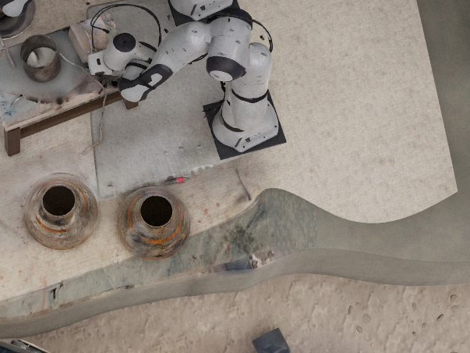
estimated width of the small metal cup near (x=44, y=69) (feet) = 0.4
the small metal cup near (x=44, y=69) depth value (feet) = 12.7
width of the weathered metal pot near (x=153, y=220) in scene (feet) = 0.8
the small weathered metal pot near (x=66, y=205) measured width (feet) = 0.8
d(the small weathered metal pot near (x=66, y=205), the weathered metal pot near (x=153, y=220)) (feet) = 1.0
